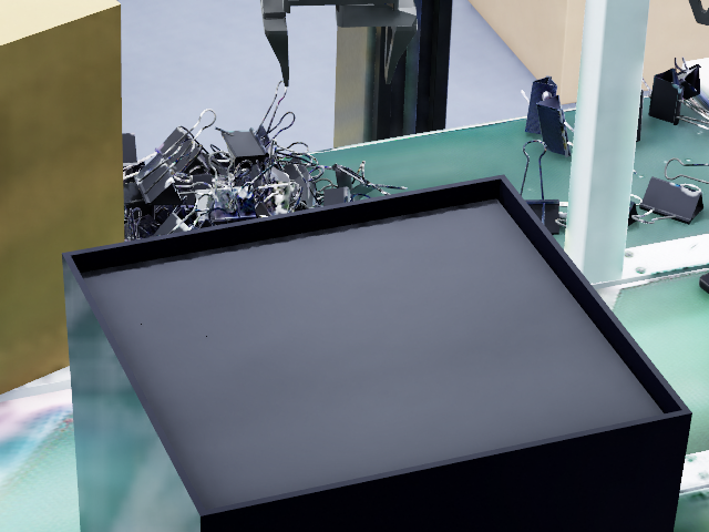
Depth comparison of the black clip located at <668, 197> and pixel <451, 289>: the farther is the black clip located at <668, 197>.
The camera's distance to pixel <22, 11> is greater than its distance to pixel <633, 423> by 0.37 m.
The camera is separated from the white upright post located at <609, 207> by 2.50 m.
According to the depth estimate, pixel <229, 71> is 4.36 m from the camera.
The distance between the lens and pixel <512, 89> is 4.34 m.
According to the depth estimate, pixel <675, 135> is 2.77 m from the camera.
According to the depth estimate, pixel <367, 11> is 2.50 m from the camera.
